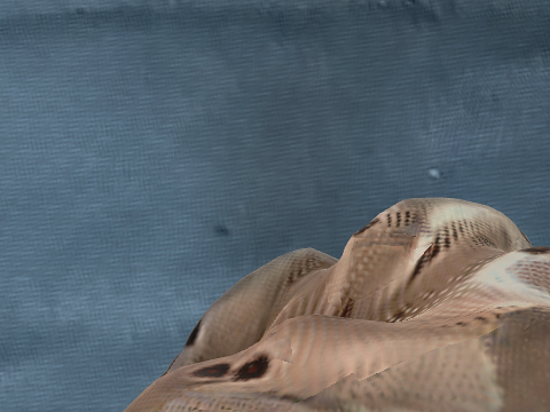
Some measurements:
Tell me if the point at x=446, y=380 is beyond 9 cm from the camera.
no
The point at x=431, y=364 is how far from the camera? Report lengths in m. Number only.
0.064
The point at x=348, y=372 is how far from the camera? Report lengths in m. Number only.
0.067
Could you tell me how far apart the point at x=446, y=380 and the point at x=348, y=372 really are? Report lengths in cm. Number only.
0.9
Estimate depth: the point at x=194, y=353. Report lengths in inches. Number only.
4.3
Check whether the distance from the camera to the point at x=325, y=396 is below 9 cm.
yes
